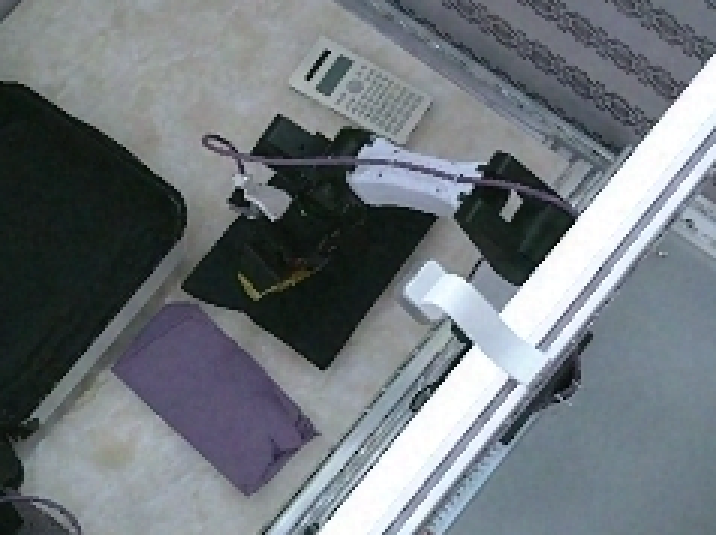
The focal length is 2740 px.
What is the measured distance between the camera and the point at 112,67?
3.471 meters

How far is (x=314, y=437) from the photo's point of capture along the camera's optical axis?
10.661 feet

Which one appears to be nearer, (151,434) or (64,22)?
(151,434)

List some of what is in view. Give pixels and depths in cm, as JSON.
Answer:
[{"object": "purple folded trousers", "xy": [191, 350], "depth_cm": 328.7}, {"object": "white calculator", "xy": [386, 103], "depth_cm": 341.0}]

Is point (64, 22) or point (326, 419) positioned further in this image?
point (64, 22)

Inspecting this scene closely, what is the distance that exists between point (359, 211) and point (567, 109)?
11.94 inches

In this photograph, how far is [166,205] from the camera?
10.898ft

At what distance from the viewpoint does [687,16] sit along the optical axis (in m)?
3.007

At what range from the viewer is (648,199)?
230.8cm

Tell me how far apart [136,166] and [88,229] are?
114 millimetres

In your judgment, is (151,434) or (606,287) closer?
(606,287)

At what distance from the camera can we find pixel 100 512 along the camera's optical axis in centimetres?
322.8

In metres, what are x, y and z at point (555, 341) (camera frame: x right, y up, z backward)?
(0.163, -0.061, -2.261)

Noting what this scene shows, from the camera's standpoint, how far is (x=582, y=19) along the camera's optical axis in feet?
10.490

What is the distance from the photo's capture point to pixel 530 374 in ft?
7.364

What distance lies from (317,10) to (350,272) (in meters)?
0.378

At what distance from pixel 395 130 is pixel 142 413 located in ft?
1.548

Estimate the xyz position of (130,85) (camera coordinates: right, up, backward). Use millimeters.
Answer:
(-286, 230, -3459)
